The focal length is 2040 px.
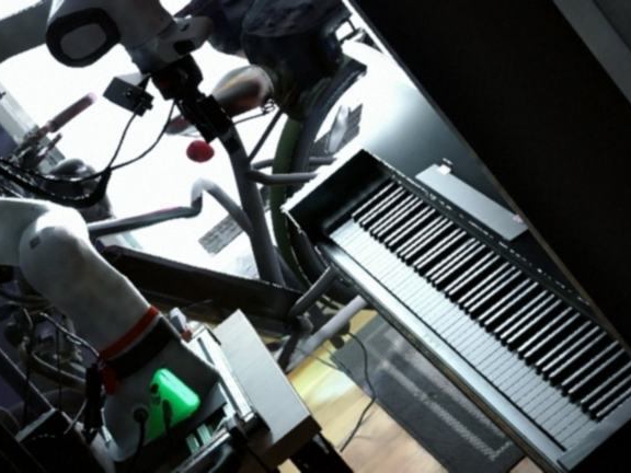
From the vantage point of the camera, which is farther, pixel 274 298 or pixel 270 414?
pixel 274 298

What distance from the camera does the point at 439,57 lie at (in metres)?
1.872

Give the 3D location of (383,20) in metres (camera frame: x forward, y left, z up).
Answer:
(1.852, -0.062, 0.196)

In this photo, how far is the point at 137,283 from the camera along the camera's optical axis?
447.3 centimetres

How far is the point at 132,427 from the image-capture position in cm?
325.5

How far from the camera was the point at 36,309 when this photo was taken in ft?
14.220

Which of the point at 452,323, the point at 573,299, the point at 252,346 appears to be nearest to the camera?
the point at 573,299

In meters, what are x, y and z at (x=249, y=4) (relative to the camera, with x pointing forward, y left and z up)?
(4.797, 0.156, 0.545)

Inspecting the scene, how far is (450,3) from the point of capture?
1863mm

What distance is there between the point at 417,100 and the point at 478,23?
1.450 meters

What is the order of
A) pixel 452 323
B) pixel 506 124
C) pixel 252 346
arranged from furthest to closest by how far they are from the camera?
1. pixel 252 346
2. pixel 452 323
3. pixel 506 124

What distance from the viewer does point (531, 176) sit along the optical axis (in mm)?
1918

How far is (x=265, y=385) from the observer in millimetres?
3258

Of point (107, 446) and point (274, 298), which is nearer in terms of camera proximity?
point (107, 446)

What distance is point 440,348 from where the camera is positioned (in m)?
2.980

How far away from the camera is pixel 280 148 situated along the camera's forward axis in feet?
15.352

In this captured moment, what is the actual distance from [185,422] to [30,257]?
1.220 feet

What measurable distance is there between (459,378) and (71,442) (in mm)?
643

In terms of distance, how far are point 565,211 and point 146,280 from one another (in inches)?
103.38

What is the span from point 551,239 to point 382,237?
1475mm

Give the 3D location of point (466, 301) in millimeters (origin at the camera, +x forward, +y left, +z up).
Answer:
(2987, -220, -95)

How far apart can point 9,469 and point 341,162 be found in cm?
90.3

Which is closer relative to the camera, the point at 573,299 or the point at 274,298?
the point at 573,299
